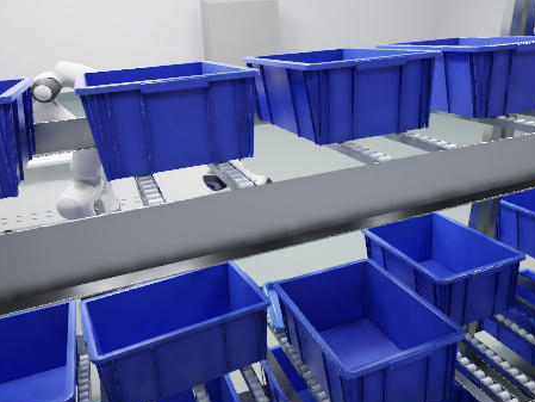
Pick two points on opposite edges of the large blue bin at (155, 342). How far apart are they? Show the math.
Real size ≈ 52.6 cm
Opposite edges: (91, 362), (266, 294)
Apparent size = sqrt((266 - 91)^2 + (362 - 294)^2) = 188 px
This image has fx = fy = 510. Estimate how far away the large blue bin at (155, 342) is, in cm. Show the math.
Distance from the camera = focal length * real size / apparent size = 510 * 52.6 / 188 = 142.7 cm
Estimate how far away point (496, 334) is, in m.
2.488
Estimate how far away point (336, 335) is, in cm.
173.6
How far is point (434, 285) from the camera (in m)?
1.674
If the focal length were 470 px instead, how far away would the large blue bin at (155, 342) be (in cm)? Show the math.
Distance from the camera = focal length * real size / apparent size = 470 * 52.6 / 188 = 131.5 cm
